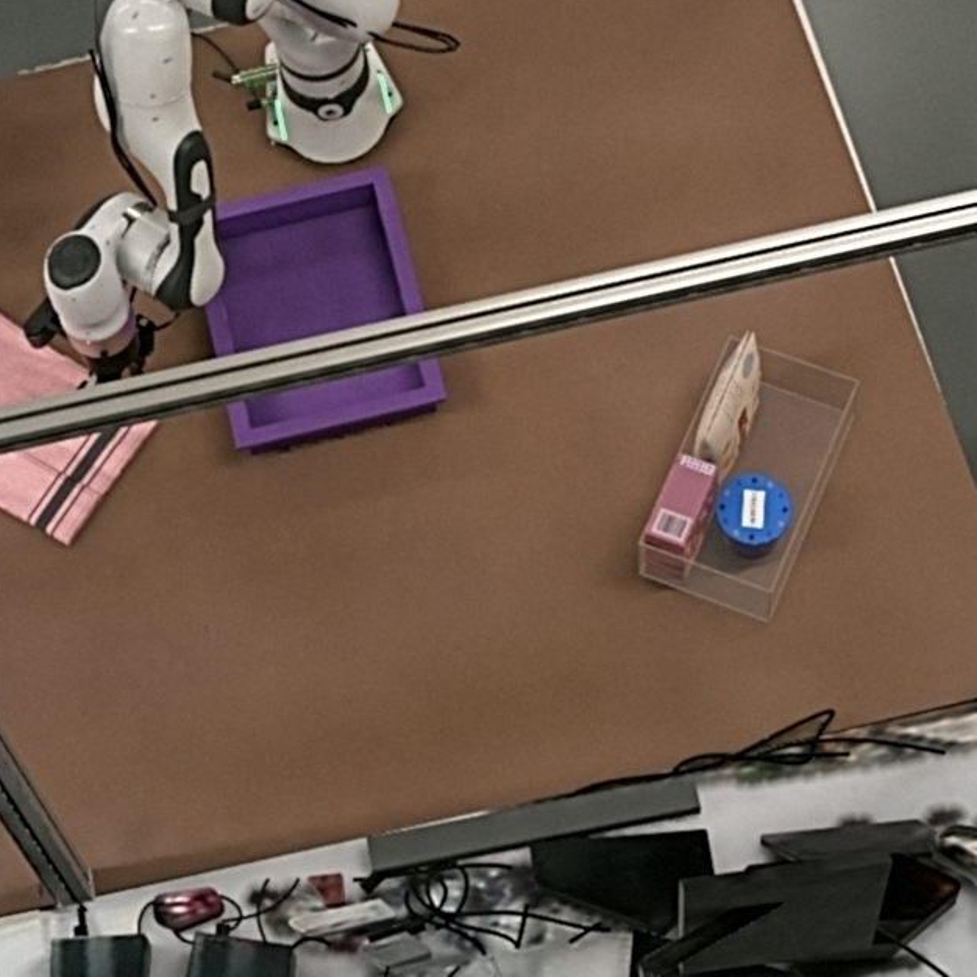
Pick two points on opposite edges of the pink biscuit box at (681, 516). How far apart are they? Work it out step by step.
Physical span ≈ 12.1 cm
Edge pixels: (667, 550), (705, 462)
Span in pixels = √((705 - 667)² + (550 - 462)²) = 96 px
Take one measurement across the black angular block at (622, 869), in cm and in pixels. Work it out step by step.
Physical span ≈ 10.4 cm
Edge pixels: (619, 835), (627, 923)
Span in pixels = √((627 - 619)² + (923 - 835)²) = 88 px
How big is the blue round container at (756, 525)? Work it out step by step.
Physical span ≈ 10.4 cm
Edge pixels: (728, 548), (772, 479)
Span in pixels = √((772 - 728)² + (548 - 479)²) = 82 px
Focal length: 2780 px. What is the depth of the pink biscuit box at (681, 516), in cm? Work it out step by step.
Distance = focal length · physical span / span in pixels = 2780 · 12.1 / 96 = 350.4 cm
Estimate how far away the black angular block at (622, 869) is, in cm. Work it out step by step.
Distance = focal length · physical span / span in pixels = 2780 · 10.4 / 88 = 328.5 cm
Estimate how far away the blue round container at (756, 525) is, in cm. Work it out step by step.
Distance = focal length · physical span / span in pixels = 2780 · 10.4 / 82 = 352.6 cm
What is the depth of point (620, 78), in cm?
381.7
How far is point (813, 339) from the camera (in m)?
3.613
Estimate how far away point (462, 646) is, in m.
3.468
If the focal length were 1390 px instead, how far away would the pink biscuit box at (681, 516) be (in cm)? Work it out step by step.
Distance = focal length · physical span / span in pixels = 1390 · 12.1 / 96 = 175.2 cm
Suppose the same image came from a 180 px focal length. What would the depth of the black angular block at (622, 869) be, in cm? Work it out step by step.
Distance = focal length · physical span / span in pixels = 180 · 10.4 / 88 = 21.3 cm
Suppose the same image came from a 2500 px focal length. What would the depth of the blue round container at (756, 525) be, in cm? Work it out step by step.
Distance = focal length · physical span / span in pixels = 2500 · 10.4 / 82 = 317.1 cm
